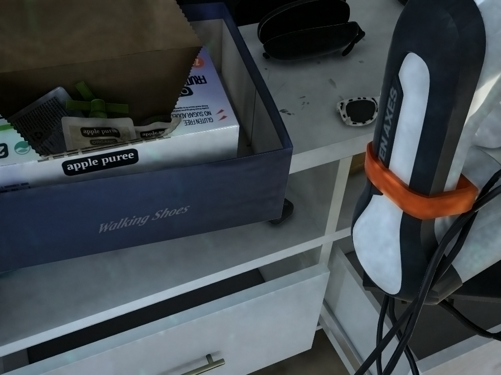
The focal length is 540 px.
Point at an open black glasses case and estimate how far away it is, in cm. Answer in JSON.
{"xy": [315, 29], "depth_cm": 79.2}
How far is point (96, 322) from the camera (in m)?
0.74
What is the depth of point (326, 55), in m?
0.85
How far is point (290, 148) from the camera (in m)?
0.52
